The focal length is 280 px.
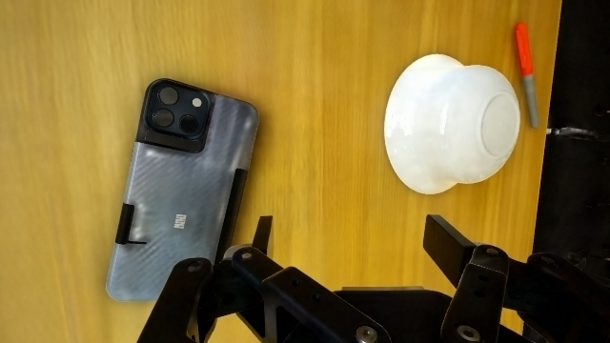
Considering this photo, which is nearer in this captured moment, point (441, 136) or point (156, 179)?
point (156, 179)

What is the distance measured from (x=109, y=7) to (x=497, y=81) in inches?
11.54

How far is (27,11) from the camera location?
5.96 inches

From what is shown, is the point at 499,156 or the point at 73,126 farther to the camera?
the point at 499,156

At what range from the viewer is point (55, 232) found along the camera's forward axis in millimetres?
170

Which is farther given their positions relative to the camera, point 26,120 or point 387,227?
point 387,227

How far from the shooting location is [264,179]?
0.224 m

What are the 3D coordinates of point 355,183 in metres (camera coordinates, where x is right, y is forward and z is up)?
(0.049, 0.264, -0.011)

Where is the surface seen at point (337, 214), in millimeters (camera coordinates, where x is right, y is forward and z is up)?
(31, 260, -41)

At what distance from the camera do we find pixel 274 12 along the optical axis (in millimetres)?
209

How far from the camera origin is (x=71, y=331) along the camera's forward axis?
0.591 feet

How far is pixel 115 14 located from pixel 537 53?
468 mm

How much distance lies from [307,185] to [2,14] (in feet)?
0.693

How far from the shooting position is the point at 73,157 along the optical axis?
169 mm

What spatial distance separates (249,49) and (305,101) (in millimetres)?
58

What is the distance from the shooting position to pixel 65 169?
168 millimetres

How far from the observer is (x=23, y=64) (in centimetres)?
15.3
